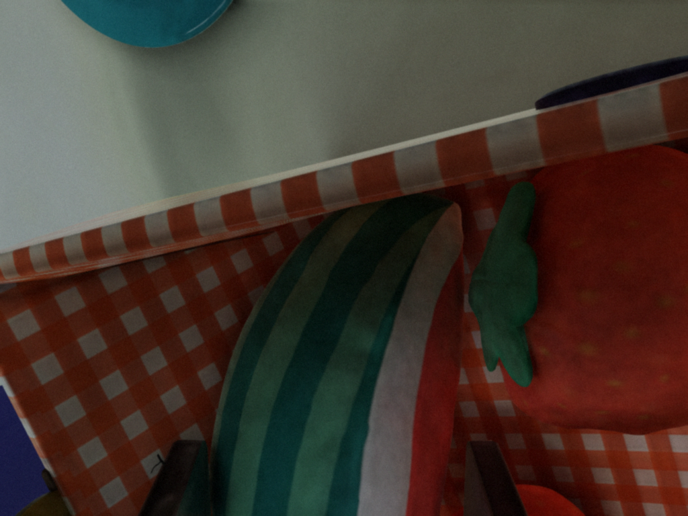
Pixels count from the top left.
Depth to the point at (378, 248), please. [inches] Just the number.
6
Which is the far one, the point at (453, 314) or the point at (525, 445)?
point at (525, 445)
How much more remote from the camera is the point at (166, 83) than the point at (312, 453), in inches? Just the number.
3
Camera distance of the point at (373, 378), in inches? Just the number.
5
